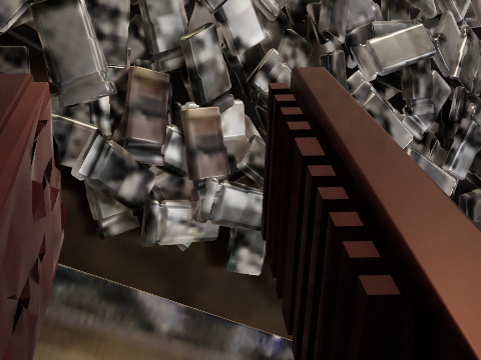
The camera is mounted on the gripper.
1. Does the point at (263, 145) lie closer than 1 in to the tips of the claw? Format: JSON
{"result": false}
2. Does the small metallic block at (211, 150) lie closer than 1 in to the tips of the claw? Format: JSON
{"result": false}
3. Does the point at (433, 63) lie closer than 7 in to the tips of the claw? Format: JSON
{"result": true}
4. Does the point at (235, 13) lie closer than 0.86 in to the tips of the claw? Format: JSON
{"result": false}
